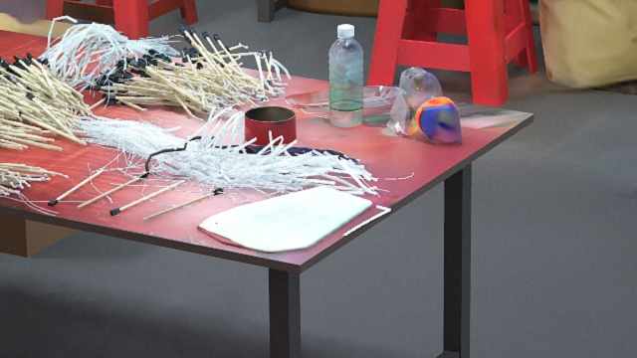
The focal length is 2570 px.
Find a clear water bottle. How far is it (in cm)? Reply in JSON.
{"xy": [351, 102], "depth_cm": 495.9}
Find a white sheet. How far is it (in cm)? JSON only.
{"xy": [304, 220], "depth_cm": 448.1}
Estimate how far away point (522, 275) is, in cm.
599.5
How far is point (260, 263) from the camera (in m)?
4.34
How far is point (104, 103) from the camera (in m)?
5.15
